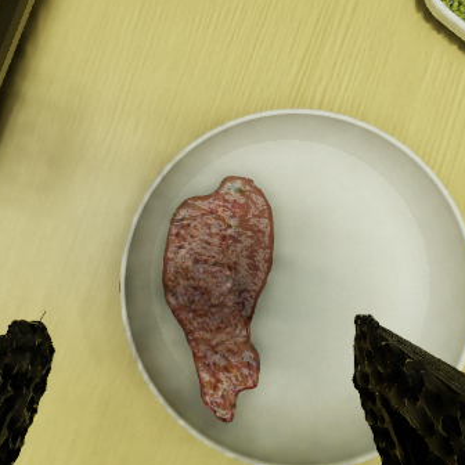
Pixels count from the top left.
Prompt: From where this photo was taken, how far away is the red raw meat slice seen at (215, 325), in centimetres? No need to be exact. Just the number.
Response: 21

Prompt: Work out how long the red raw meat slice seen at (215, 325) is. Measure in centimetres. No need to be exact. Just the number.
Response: 14

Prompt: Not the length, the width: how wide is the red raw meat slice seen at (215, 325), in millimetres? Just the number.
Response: 60

